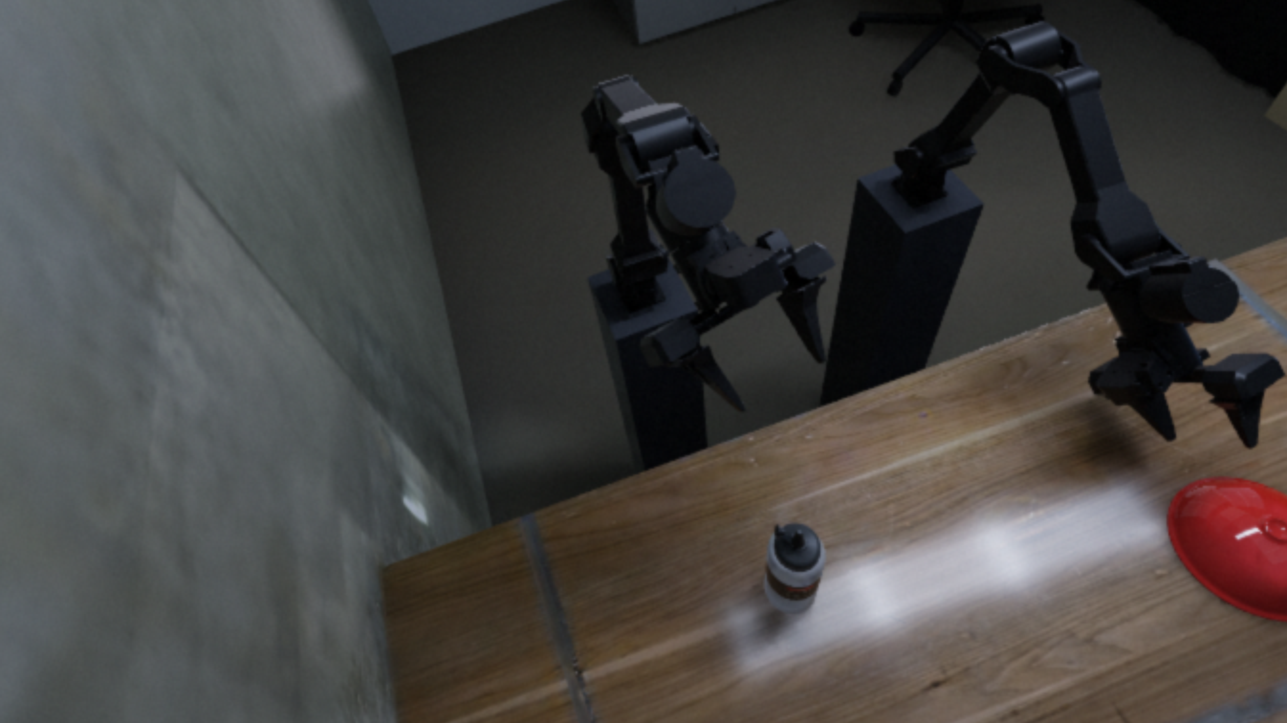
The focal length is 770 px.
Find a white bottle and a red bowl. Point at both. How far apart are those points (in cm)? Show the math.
White bottle: pixel (802, 569), depth ≈ 80.8 cm
Red bowl: pixel (1259, 536), depth ≈ 83.8 cm
Offset in the image plane ≈ 51.0 cm
Depth offset = 83.8 − 80.8 = 3.0 cm
Distance = √(offset in the image plane² + depth offset²) = √(51.0² + 3.0²) = 51.1 cm
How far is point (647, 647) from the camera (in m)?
0.93
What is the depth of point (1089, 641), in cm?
85.1
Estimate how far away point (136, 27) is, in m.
0.87
